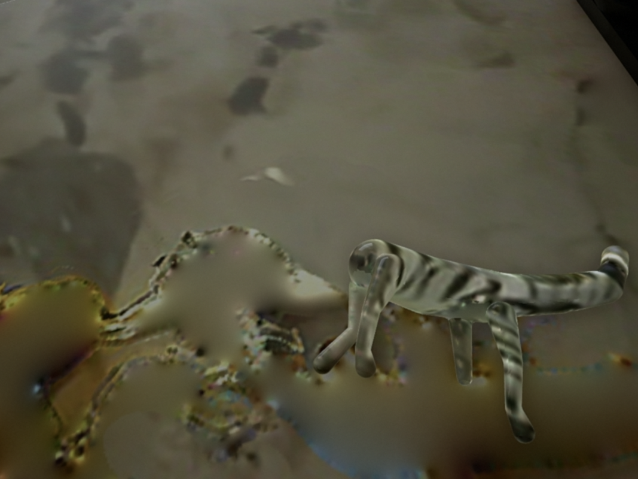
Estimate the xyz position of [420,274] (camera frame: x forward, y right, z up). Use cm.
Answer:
(20.1, 4.1, -1.4)

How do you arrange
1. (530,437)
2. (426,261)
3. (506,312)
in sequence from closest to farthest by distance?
(530,437)
(506,312)
(426,261)

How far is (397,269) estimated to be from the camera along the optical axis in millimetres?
198

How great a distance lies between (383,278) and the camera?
19.6cm

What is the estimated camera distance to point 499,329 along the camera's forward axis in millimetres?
181

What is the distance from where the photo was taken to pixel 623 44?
0.268 metres

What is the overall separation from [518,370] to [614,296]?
0.055m

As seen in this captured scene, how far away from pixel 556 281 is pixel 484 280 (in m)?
0.027

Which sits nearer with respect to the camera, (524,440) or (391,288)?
(524,440)

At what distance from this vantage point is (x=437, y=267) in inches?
7.97

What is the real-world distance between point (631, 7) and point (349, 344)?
234 mm

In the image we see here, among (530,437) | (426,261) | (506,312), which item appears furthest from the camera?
(426,261)

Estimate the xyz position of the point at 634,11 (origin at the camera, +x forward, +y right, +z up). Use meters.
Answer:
(0.269, 0.167, 0.121)

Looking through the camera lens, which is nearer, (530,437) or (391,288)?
(530,437)

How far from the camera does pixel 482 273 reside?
0.200 metres

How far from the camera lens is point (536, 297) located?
0.192 m

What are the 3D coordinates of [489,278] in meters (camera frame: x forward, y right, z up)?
(0.198, 0.067, -0.015)

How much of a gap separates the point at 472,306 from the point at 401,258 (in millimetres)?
33

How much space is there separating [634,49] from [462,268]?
16.5cm

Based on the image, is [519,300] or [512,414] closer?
[512,414]

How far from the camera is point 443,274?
200 millimetres

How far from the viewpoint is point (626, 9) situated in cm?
27.2
